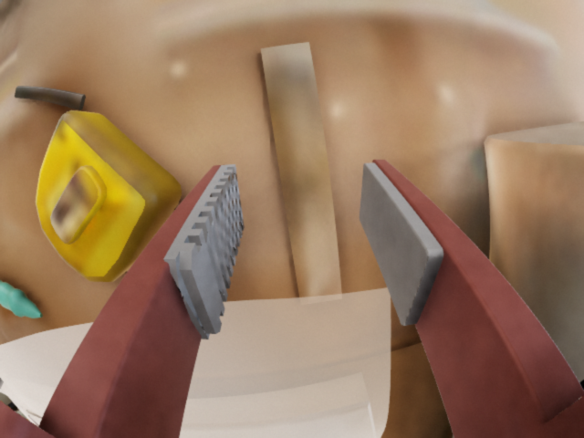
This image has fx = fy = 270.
the point at <432, 5> left/right of gripper = right
the point at <148, 67> offset from gripper (L/R) (inches) = left 2.4
sideways and up-down gripper shift to the point at <83, 311> (inches) = left 5.0, down 3.0
